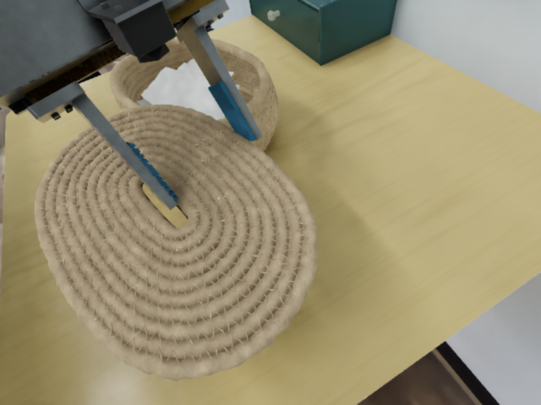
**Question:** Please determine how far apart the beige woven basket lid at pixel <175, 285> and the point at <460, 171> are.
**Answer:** About 308 mm

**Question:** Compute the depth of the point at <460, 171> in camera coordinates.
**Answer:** About 313 mm

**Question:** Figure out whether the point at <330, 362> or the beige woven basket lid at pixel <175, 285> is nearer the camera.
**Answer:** The beige woven basket lid at pixel <175, 285>

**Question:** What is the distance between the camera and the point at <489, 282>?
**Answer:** About 247 mm

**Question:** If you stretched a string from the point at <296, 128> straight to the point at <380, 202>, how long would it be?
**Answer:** About 150 mm

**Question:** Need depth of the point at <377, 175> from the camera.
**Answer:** About 325 mm

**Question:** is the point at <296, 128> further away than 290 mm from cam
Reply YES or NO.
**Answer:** YES

